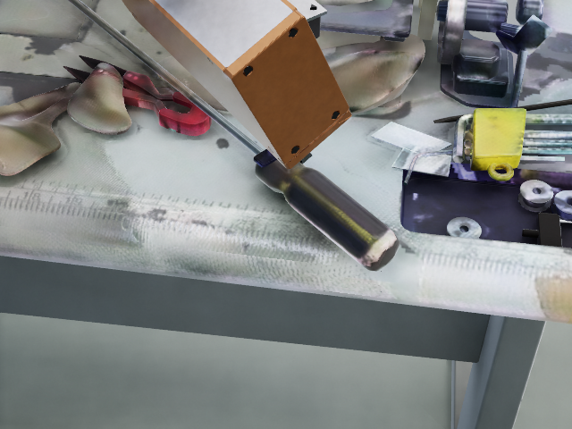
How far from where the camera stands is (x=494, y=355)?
1.193 metres

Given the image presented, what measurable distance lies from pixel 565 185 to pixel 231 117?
231 millimetres

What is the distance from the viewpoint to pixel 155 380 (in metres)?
1.573

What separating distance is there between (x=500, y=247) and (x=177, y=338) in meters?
0.996

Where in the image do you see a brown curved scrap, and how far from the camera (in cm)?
(37, 137), 72.8 cm

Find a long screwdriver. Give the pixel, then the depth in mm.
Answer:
(337, 207), 668 mm

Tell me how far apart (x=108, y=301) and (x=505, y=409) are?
0.478 metres

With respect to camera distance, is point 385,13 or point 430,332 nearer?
point 385,13

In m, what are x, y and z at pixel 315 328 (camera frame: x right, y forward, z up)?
(0.035, 1.302, -0.134)

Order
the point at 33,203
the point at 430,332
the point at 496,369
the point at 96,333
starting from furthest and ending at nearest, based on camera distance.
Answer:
the point at 96,333 > the point at 430,332 > the point at 496,369 > the point at 33,203

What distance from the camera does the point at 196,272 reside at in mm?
705

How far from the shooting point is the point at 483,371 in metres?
1.261

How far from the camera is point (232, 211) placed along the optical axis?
0.703 m

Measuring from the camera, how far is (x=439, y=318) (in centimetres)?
126.4

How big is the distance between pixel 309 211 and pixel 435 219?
95 millimetres

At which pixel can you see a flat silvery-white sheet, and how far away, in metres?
[399,134], 0.755 metres

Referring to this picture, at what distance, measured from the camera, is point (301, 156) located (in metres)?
0.555

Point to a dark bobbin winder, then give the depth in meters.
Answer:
(485,67), 0.768 meters

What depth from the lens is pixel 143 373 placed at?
1581 mm

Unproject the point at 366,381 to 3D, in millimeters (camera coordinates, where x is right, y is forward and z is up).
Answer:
(116, 1581, -238)

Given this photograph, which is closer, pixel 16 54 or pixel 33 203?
pixel 33 203
